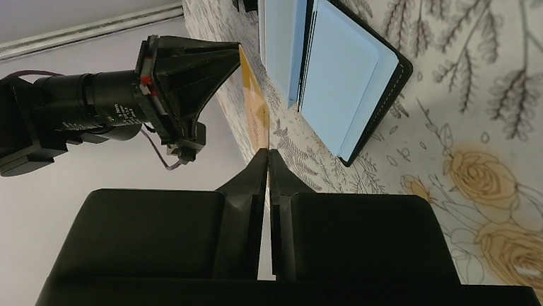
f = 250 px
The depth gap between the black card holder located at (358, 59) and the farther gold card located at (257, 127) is 2.2cm.
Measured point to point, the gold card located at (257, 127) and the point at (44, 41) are 73.4cm apart.
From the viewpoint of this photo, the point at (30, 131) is 24.5cm away.
